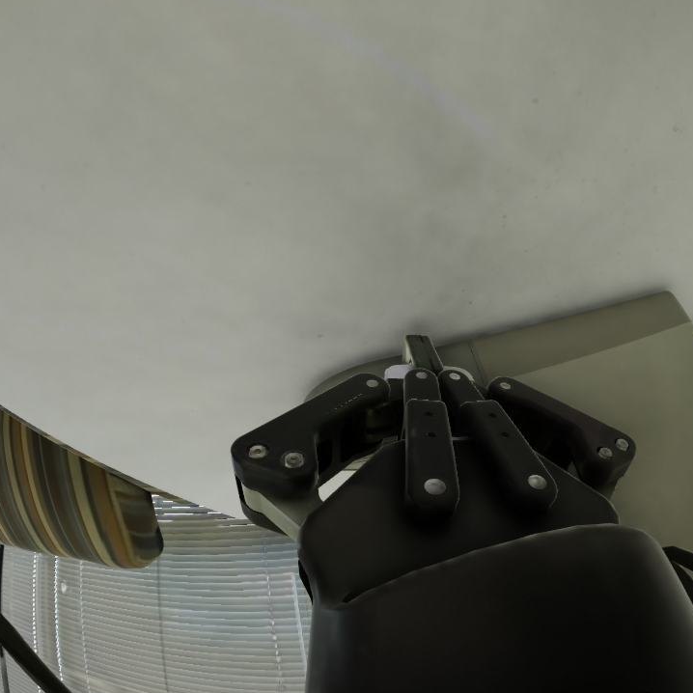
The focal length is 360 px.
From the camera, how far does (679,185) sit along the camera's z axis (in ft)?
0.361

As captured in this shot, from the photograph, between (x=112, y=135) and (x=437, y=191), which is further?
(x=437, y=191)

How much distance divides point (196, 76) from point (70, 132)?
4.1 centimetres

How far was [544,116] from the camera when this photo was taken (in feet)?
0.290

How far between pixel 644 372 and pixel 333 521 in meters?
0.182

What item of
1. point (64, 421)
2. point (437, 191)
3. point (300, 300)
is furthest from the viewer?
point (64, 421)

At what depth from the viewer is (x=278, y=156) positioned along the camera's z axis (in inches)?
3.68

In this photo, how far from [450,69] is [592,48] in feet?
0.170

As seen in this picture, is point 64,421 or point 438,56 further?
point 64,421

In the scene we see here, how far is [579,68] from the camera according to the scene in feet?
0.240

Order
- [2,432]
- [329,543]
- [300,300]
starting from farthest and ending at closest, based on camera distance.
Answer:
[2,432] → [300,300] → [329,543]

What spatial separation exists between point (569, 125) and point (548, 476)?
0.110 meters

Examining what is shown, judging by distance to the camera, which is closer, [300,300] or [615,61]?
[615,61]

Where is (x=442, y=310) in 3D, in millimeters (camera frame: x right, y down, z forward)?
(44, -17, 163)

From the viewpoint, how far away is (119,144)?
0.077 metres

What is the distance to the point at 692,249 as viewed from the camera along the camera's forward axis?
148 millimetres

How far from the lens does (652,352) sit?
154mm

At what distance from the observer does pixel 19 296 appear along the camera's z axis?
108mm

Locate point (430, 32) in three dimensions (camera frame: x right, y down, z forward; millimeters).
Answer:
(23, -81, 67)

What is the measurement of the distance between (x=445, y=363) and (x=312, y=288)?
0.256 ft

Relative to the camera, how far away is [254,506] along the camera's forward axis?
0.089 metres

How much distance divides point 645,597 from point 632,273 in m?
0.198

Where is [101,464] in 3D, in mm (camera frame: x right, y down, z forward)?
(-328, 160, 392)
